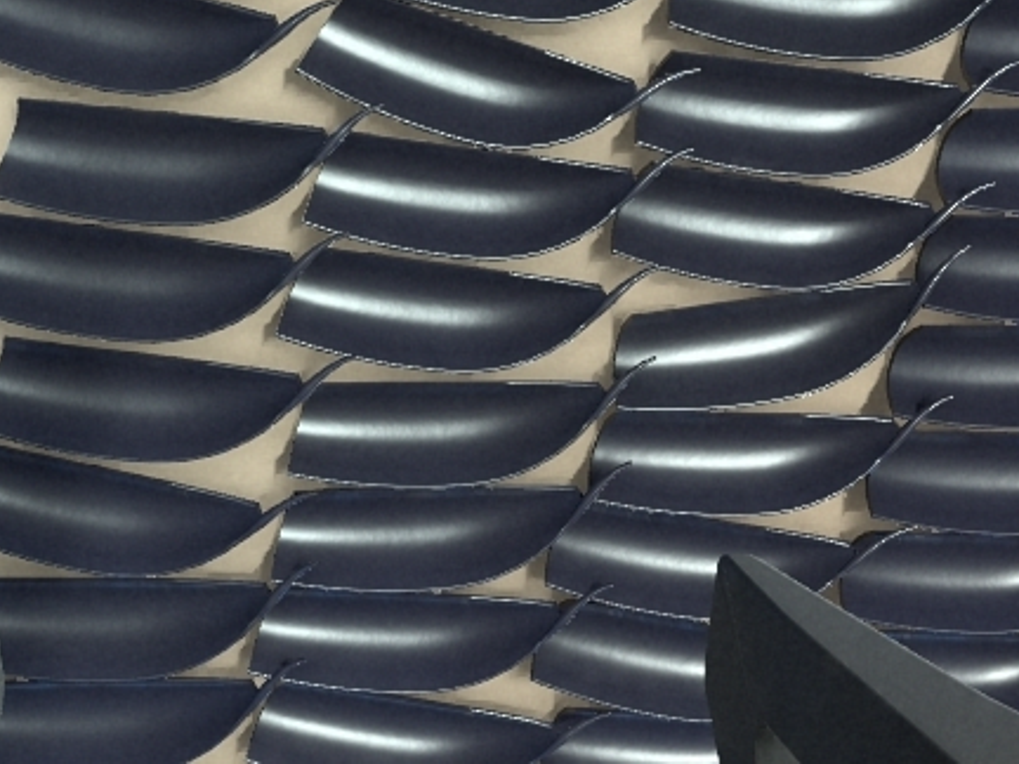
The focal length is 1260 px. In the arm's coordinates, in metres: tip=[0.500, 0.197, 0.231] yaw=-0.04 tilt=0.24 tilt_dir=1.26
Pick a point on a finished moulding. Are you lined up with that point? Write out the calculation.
Finished moulding: pixel (463, 536)
Where the gripper would land: (313, 193)
Error right in the image ≈ 0.049 m
Error up in the image ≈ -0.116 m
Image right, in the arm's axes = (cos(yaw), sin(yaw)) = (cos(-0.04), sin(-0.04)) = (0.999, -0.040)
Image up, in the arm's axes = (-sin(yaw), cos(yaw)) = (0.040, 0.999)
Move = error right * image right + error up * image up = 0.049 * (0.999, -0.040) + (-0.116) * (0.040, 0.999) = (0.044, -0.118) m
New position = tip + move = (0.500, 0.197) + (0.044, -0.118) = (0.544, 0.079) m
Length of the move = sqrt(0.044^2 + (-0.118)^2) = 0.126 m
Lined up (within 0.02 m)? 0.126 >= 0.02, so no
